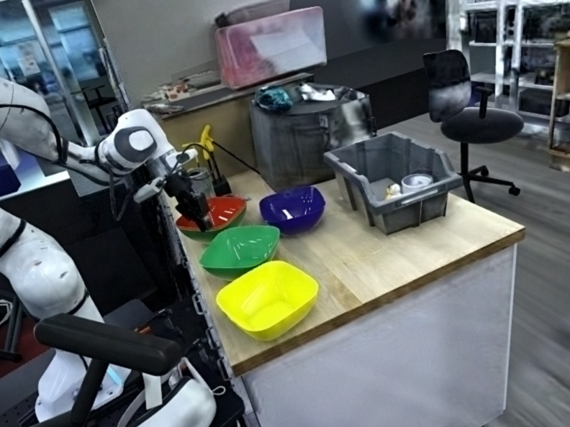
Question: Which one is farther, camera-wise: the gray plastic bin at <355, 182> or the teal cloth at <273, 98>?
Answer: teal cloth

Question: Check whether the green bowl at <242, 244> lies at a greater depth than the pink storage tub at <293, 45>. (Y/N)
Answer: N

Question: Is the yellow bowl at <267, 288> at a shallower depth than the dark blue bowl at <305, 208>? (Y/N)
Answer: Y

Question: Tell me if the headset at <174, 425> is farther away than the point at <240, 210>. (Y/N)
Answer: N

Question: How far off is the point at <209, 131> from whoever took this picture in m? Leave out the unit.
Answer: 1.65

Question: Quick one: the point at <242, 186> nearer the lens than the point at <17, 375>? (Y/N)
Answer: N

